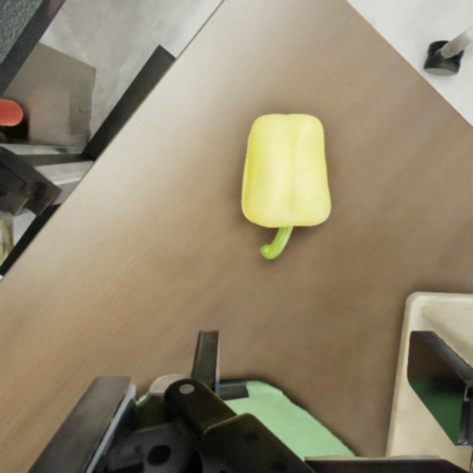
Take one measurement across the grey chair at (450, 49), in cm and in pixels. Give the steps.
Actual size ≈ 6.3 cm
Edges: (434, 41), (463, 55)
Apparent size = √((463 - 434)² + (55 - 41)²) = 32 px
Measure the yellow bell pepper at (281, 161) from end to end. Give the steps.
Actual size ≈ 6.4 cm
Edges: (277, 113), (289, 237)
Apparent size = √((289 - 277)² + (237 - 113)²) = 125 px
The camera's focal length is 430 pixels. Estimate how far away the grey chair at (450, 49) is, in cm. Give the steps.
Depth = focal length × actual size / apparent size = 430 × 6.3 / 32 = 84.7 cm
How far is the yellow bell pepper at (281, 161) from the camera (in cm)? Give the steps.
Depth = focal length × actual size / apparent size = 430 × 6.4 / 125 = 22.0 cm
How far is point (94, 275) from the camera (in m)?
0.262
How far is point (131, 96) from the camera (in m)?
0.866
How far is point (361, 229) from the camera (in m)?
0.257
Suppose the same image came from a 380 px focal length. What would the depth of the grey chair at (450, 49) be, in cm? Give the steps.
Depth = focal length × actual size / apparent size = 380 × 6.3 / 32 = 74.8 cm
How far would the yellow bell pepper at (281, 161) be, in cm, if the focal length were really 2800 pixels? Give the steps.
Depth = focal length × actual size / apparent size = 2800 × 6.4 / 125 = 143.4 cm
